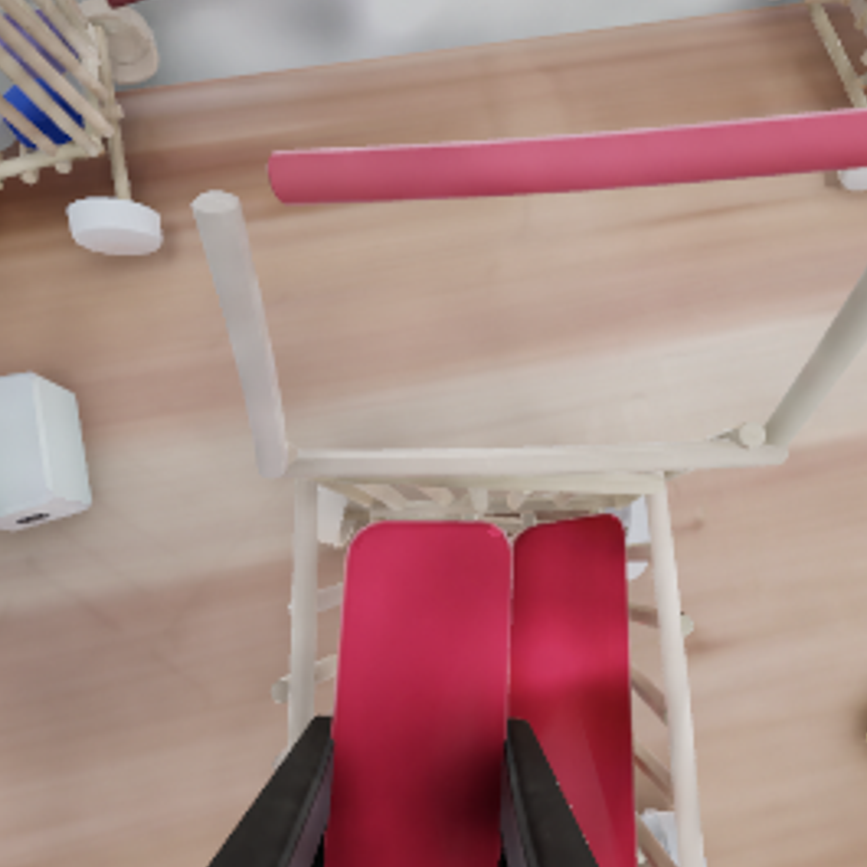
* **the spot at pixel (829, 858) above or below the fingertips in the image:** below
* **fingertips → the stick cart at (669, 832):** 4.8 inches
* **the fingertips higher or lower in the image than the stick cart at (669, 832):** higher
